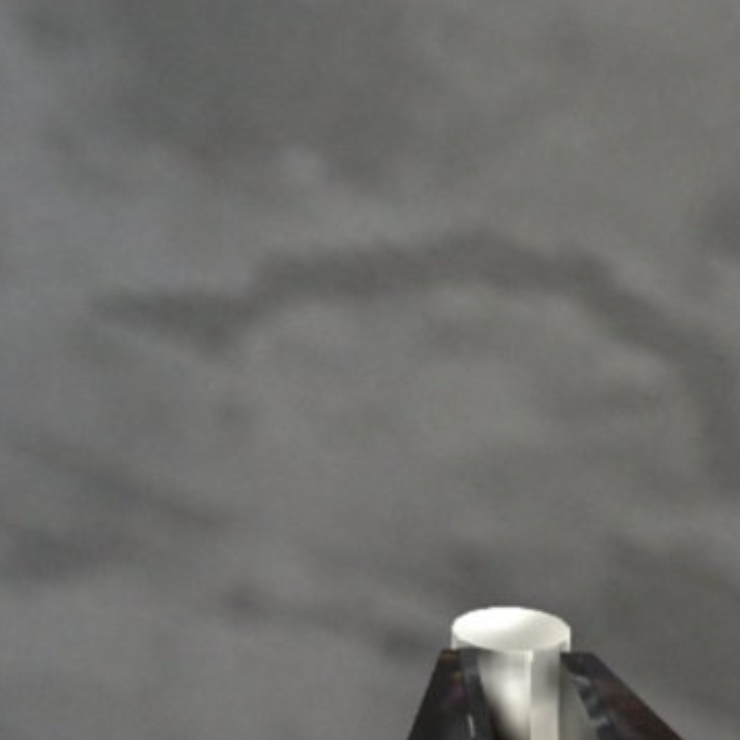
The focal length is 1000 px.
Depth reading at the surface at (258, 479)? In cm, please.
=> 14.2cm
What's the range from the camera to the surface at (637, 533)? In cm, please.
=> 14.1cm
how far between the surface at (204, 11) and the surface at (637, 533)
In cm, please.
=> 9.3cm
